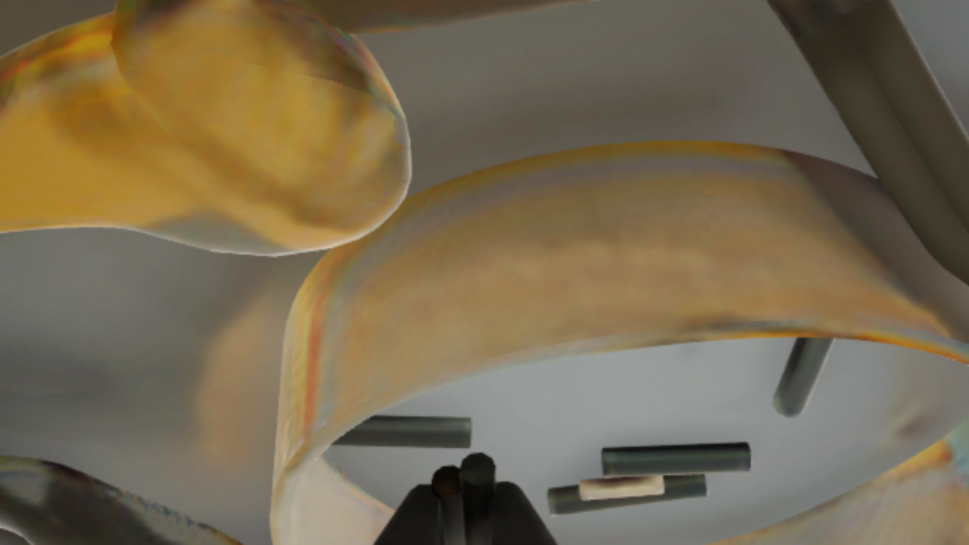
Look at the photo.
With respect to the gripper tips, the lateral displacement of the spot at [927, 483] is 2.2 inches to the right.
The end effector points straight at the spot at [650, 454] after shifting 0.9 inches to the right and 0.1 inches up.
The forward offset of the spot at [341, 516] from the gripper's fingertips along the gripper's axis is 0.3 inches.
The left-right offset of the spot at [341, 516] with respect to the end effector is 0.6 inches to the left.
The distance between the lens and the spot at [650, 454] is 4.8 inches.
